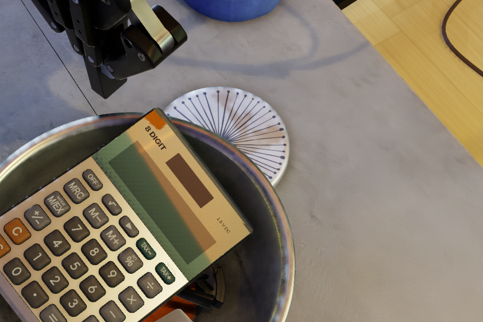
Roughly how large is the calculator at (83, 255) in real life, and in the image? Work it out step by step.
Real size ≈ 14.3 cm
Edges: (13, 311), (204, 162)
Size in the image = √((204 − 13)² + (311 − 162)²) = 242 px
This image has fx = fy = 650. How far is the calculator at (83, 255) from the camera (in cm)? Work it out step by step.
Distance from the camera = focal length × real size ÷ size in the image = 650 × 14.3 ÷ 242 = 38.4 cm
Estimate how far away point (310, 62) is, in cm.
52.3
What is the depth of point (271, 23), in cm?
53.9
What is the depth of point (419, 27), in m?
1.510
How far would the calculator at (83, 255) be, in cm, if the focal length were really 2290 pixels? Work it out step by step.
Distance from the camera = focal length × real size ÷ size in the image = 2290 × 14.3 ÷ 242 = 135.3 cm
